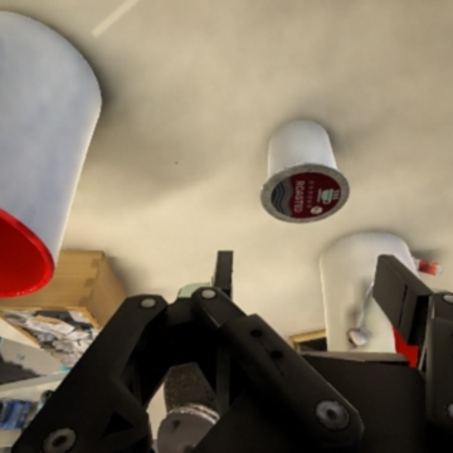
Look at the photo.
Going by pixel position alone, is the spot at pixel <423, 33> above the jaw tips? yes
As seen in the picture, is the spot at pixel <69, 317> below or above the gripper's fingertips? below
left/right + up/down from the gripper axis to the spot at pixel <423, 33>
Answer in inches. right by 2.5 inches, then up by 4.2 inches
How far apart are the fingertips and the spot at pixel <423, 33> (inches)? 5.1 inches
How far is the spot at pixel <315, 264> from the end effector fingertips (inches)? 7.6 inches
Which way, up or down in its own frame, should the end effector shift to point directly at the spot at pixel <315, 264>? down
